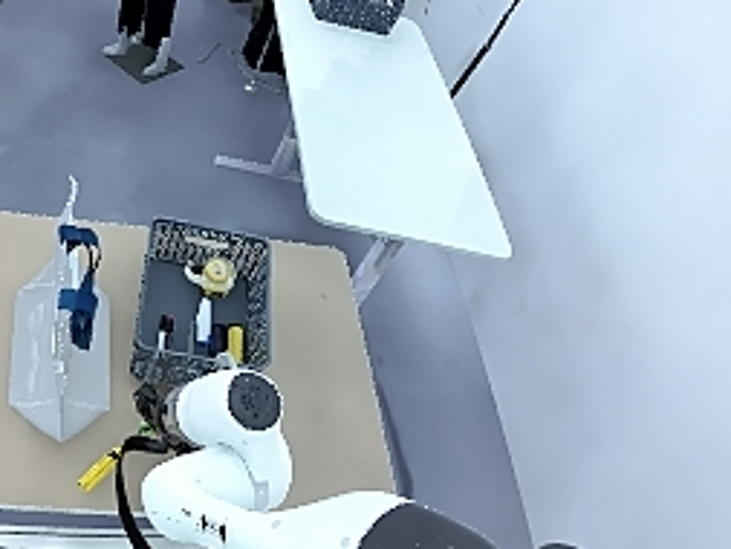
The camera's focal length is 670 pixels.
> Which would the camera see as farther away: the translucent white bag at 76,339 or the grey basket at 157,287? Answer in a sentence.
Of the translucent white bag at 76,339 and the grey basket at 157,287, the more distant from the viewpoint is the grey basket.
> Compute the depth of pixel 417,85 in camera coordinates. Answer in a sentence.
The distance between the lens and pixel 417,85 is 7.0 feet.
> In the actual world, pixel 327,15 is how far from the translucent white bag at 76,339? Answer in a sentence.
The vector from pixel 327,15 to the translucent white bag at 76,339 has a length of 5.1 feet.
> Which one is closer to the lens, pixel 281,200 or pixel 327,15, in this image? Answer in a sentence.
Of pixel 281,200 and pixel 327,15, the lower depth value goes to pixel 327,15.
